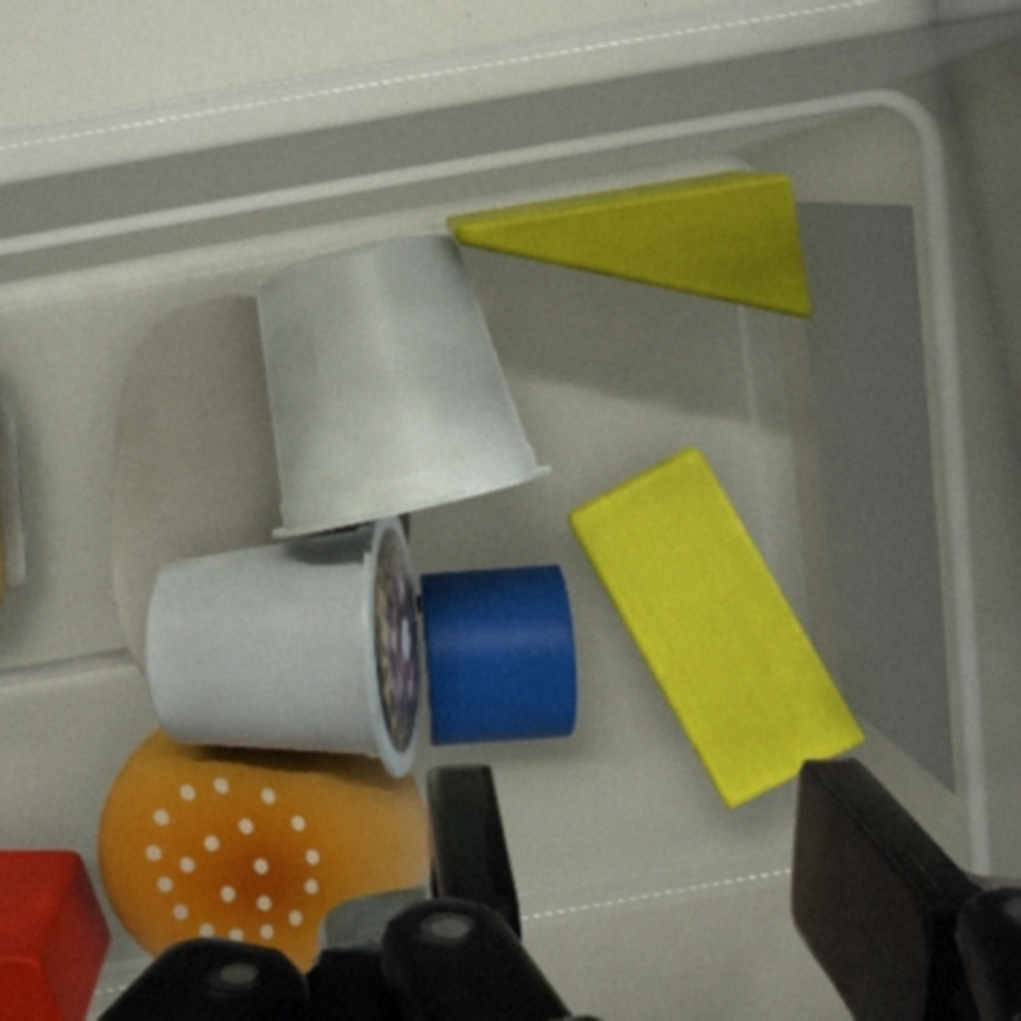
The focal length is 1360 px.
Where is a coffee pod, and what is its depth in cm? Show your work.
Position in the image: (279, 677)
Edges: (145, 645), (421, 645)
Size in pixels = 421 − 145 = 276 px
Real size ≈ 5.3 cm
Distance = focal length × real size / size in pixels = 1360 × 5.3 / 276 = 26.1 cm
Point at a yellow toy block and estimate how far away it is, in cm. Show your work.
Position in the image: (685, 588)
Edges: (646, 665), (780, 590)
Size in pixels = √((780 − 646)² + (665 − 590)²) = 154 px
Real size ≈ 3.0 cm
Distance = focal length × real size / size in pixels = 1360 × 3.0 / 154 = 26.5 cm
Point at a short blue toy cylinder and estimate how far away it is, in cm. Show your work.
Position in the image: (494, 664)
Edges: (493, 568), (506, 742)
Size in pixels = √((506 − 493)² + (742 − 568)²) = 174 px
Real size ≈ 3.5 cm
Distance = focal length × real size / size in pixels = 1360 × 3.5 / 174 = 27.4 cm
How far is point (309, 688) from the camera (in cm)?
23.7
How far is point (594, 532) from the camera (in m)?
0.272
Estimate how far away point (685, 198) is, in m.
0.229
